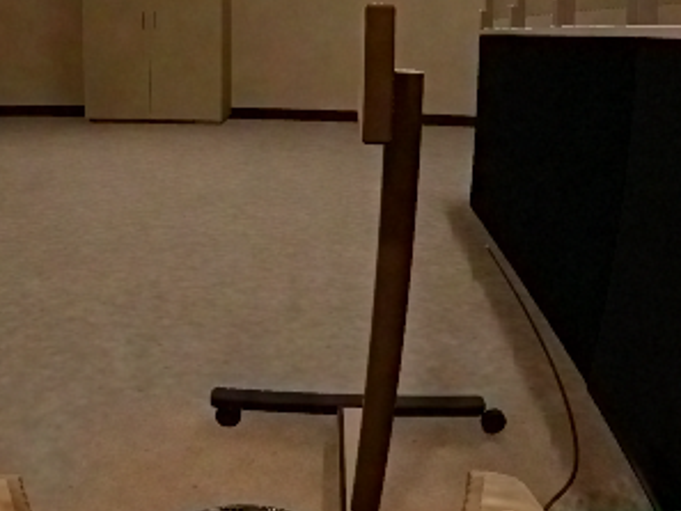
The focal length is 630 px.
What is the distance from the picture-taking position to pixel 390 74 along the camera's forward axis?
59.8 cm

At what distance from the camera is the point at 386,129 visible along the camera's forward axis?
616 mm

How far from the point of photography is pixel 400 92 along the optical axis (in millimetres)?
682

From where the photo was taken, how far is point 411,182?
0.718 meters

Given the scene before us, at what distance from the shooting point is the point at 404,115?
69.0cm

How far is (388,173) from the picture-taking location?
71.8cm

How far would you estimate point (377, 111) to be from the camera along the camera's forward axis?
2.002 feet
